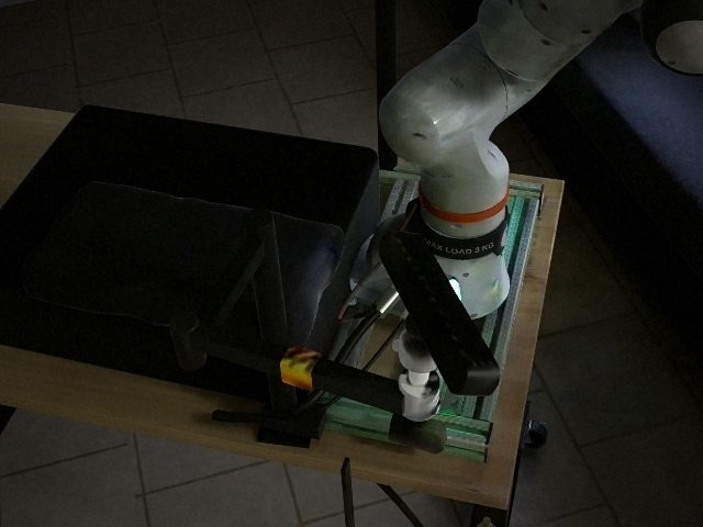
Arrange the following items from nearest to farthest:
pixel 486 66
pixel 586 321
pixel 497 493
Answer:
1. pixel 486 66
2. pixel 497 493
3. pixel 586 321

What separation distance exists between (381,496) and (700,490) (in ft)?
2.143

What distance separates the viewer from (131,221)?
1285 mm

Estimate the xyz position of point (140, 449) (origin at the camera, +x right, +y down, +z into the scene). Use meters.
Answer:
(-0.459, 0.405, 2.145)

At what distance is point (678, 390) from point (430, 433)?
1.193 m

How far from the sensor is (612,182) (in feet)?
8.031

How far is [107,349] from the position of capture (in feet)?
4.368

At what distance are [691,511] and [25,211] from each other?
1417mm

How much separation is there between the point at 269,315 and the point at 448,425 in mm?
296

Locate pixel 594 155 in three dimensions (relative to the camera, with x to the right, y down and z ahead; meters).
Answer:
(0.618, -0.275, 2.507)

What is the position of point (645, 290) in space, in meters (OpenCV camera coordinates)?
(0.717, 0.066, 2.407)

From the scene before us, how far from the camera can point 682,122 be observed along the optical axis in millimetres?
2178

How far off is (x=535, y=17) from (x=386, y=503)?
130.8 centimetres

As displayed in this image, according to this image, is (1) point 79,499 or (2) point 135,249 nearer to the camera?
(2) point 135,249

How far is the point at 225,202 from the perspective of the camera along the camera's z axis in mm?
1370

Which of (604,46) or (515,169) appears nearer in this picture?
(604,46)

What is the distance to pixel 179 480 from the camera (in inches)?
82.16

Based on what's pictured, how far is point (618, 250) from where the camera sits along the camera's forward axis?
249.5 cm

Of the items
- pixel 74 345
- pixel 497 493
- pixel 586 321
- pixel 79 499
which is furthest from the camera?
pixel 586 321

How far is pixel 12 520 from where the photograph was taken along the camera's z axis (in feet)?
6.671

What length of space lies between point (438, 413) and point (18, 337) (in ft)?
1.950

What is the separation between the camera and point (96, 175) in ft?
4.670

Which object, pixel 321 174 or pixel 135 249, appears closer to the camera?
pixel 135 249
